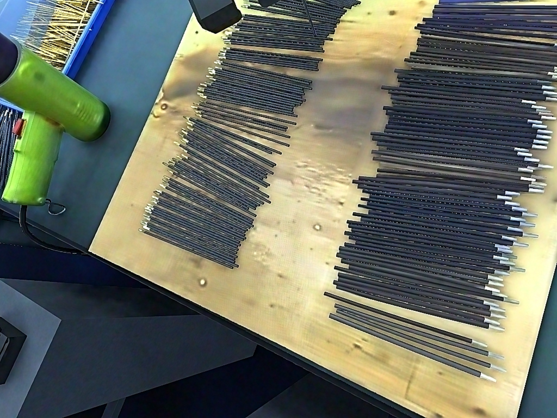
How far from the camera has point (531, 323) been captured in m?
0.267

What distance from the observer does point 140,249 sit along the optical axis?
16.06 inches

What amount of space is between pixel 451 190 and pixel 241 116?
0.773 ft

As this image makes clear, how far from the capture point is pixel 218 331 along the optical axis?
0.822 m

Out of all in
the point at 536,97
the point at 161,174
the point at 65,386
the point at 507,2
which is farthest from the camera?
the point at 65,386

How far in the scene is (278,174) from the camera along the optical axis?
14.77 inches

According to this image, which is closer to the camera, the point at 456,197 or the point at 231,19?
the point at 456,197

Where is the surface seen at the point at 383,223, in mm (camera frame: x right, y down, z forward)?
(96, 13, 322)

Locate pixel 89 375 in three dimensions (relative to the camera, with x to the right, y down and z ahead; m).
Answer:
(-0.268, 0.235, 0.499)

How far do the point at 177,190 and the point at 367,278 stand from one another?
23.5 cm

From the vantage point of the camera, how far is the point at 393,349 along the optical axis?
0.967 feet

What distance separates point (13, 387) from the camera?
42.7 centimetres

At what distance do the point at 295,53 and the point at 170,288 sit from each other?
0.299 m

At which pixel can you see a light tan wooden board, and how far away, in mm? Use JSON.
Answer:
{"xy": [360, 61], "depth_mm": 374}

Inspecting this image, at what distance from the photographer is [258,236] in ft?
1.195

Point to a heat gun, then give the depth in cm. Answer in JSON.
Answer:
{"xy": [80, 115], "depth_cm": 44.3}

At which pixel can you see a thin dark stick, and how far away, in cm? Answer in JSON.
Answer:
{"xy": [344, 313], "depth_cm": 31.4}

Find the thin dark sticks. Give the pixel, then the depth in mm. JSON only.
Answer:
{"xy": [397, 270], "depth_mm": 308}

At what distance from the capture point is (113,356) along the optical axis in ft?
1.745

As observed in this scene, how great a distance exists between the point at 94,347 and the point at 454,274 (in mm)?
471

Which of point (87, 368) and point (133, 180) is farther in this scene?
point (87, 368)
